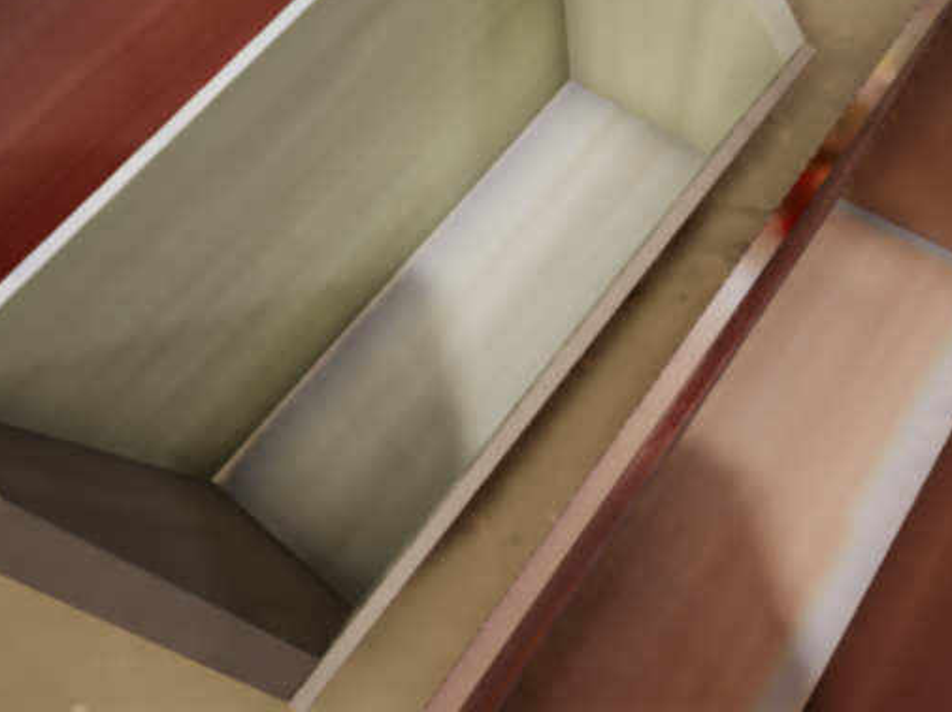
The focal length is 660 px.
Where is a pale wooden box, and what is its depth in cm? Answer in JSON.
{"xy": [206, 458], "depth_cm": 11.4}
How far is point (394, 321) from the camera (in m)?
0.13
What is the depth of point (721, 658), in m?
0.10
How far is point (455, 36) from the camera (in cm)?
10.6
